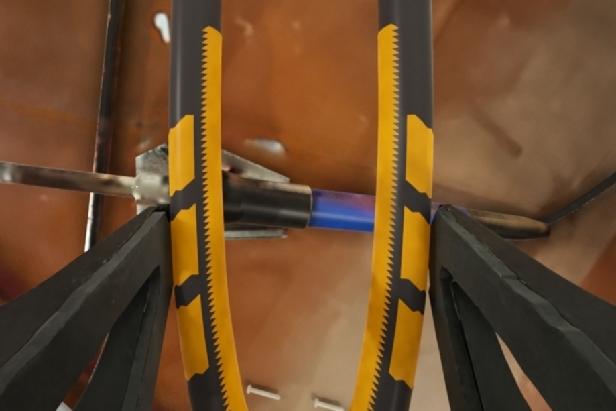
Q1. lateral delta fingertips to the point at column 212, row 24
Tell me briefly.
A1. 0.8 inches left, roughly.

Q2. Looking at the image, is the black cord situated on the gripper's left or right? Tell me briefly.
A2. Hmm, right.

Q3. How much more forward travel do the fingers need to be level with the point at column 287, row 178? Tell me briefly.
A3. Approximately 3.2 inches.

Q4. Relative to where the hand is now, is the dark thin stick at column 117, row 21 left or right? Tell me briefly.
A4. Easy: left.

